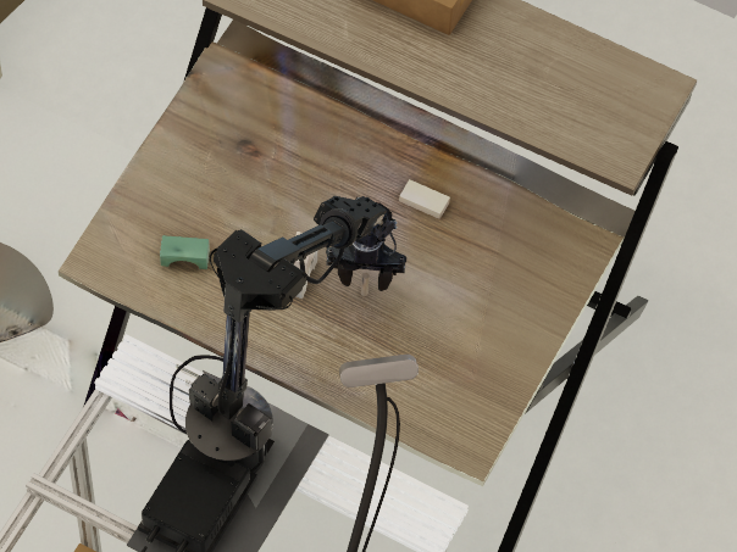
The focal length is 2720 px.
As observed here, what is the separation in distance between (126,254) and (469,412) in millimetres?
500

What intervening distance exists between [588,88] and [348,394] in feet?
1.686

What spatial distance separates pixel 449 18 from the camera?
3.566m

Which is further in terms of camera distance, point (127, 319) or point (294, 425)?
point (127, 319)

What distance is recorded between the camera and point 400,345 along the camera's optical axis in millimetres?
3520

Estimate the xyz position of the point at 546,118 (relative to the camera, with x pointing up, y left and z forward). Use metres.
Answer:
(0.205, -0.231, 3.542)

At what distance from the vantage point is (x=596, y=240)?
360.5cm

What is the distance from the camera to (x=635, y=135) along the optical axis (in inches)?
139.09

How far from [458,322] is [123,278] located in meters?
0.440

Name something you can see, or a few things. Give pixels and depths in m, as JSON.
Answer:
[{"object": "wooden block", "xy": [428, 198], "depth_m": 3.612}, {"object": "green arch block", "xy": [198, 247], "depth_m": 3.546}]

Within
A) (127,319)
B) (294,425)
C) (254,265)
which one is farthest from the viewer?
(127,319)

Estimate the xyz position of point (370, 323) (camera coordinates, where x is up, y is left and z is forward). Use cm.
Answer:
(-6.2, -0.2, 353.4)

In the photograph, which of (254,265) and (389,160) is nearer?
(254,265)

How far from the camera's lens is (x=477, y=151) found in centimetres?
367.1

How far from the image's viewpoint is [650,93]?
11.699 ft

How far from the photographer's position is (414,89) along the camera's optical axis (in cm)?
355.7

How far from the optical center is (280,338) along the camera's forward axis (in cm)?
351.9

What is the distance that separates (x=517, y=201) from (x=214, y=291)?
16.77 inches
